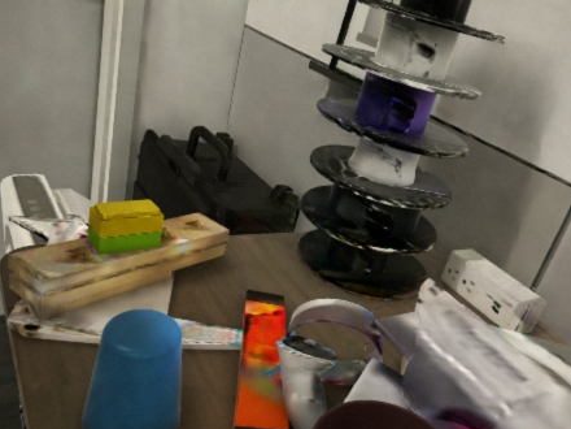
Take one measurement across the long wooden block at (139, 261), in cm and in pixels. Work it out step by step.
Actual size ≈ 22.8 cm
Edge pixels: (13, 290), (224, 243)
Size in the image = √((224 - 13)² + (290 - 243)²) = 216 px
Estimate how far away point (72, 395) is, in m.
0.423
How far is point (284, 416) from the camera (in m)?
0.439
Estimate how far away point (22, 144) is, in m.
1.419
